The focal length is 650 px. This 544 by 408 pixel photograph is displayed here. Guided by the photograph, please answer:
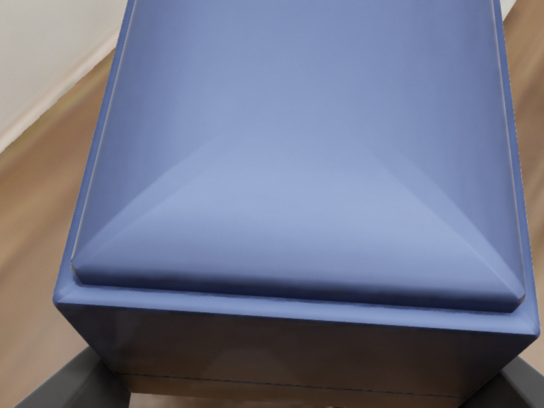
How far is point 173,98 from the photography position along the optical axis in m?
0.08

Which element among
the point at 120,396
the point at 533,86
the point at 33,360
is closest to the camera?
the point at 120,396

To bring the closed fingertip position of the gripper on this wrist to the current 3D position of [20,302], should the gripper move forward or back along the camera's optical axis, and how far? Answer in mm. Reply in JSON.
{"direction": "forward", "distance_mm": 72}

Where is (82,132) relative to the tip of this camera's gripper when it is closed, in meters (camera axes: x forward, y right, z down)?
(0.102, -0.066, -0.050)

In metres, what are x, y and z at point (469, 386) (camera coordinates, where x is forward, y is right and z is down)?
(0.095, 0.029, 0.027)

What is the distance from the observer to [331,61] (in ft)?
0.28

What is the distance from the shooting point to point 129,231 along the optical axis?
0.244 ft

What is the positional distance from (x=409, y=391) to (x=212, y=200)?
0.158 ft

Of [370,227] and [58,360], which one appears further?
[58,360]

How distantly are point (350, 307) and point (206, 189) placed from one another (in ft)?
0.07

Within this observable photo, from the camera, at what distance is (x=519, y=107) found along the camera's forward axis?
0.732 ft

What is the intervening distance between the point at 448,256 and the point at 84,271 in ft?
0.14

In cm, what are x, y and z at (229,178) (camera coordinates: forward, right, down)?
(7.6, -0.5, -0.3)

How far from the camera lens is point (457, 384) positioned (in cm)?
9.5

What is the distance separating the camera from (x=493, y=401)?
93 mm

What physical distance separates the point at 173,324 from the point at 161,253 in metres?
0.01

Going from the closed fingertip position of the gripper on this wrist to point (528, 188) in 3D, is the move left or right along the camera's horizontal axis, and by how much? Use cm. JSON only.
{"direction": "right", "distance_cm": 7.9}

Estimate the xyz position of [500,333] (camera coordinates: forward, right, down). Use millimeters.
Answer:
(74, 26, 15)

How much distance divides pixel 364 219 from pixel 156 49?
0.120 feet

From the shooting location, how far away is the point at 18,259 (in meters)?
0.19

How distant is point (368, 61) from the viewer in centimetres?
8.4

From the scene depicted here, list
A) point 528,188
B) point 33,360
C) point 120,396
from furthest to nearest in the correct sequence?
point 528,188 > point 33,360 > point 120,396

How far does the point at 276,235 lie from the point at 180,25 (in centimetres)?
3.4

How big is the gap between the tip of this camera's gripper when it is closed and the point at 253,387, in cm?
1.2

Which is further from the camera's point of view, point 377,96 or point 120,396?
point 120,396

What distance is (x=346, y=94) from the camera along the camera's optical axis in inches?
3.22
